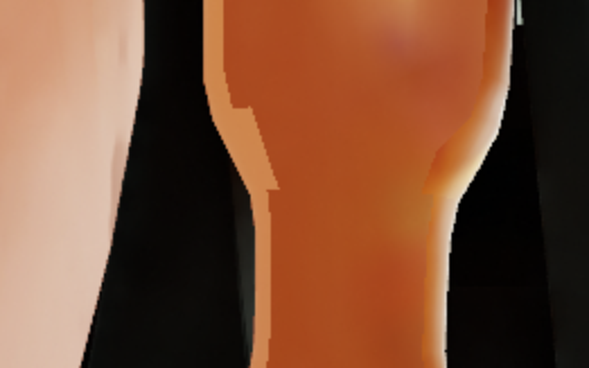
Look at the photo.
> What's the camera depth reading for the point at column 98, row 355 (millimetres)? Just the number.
143
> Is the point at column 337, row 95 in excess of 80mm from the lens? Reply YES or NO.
YES
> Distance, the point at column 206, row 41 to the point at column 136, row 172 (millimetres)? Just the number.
25
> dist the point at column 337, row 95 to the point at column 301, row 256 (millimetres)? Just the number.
14
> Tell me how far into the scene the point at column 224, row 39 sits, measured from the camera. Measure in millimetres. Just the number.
106
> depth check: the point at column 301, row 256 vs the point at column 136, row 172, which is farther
point at column 136, row 172
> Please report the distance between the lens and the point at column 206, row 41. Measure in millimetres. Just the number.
110
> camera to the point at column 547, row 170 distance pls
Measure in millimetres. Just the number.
119
